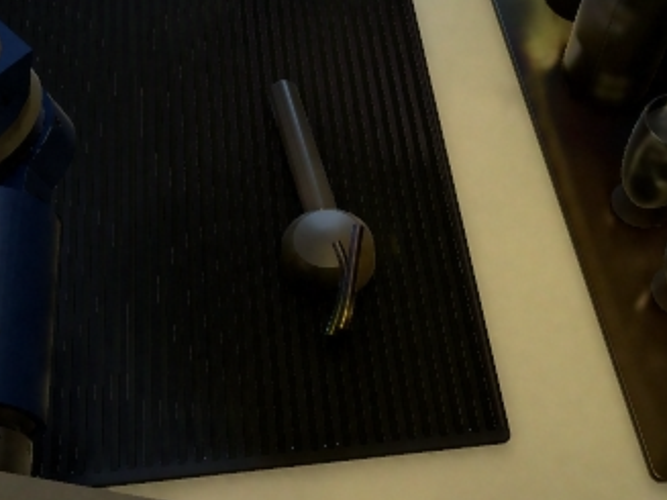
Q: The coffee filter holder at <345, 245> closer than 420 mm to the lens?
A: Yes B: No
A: B
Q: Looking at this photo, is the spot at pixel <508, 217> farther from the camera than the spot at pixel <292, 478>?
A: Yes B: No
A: A
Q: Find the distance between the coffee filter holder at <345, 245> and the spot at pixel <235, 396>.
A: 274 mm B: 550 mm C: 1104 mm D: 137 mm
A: D
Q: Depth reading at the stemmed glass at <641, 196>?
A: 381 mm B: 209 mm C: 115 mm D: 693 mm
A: D
